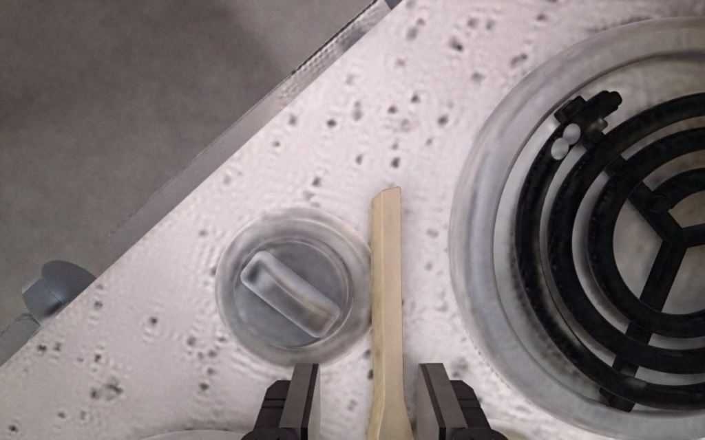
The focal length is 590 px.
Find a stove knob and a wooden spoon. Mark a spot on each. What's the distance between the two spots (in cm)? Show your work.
Stove knob: at (289, 302), depth ≈ 17.3 cm
Wooden spoon: at (387, 334), depth ≈ 18.3 cm
Gap across the image ≈ 3.2 cm
Depth gap = 18.3 - 17.3 = 1.0 cm
Distance = sqrt(gap across the image^2 + depth gap^2) = sqrt(3.2^2 + 1.0^2) = 3.4 cm
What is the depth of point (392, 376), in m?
0.184
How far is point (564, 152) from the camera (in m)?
0.169
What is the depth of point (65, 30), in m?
0.774
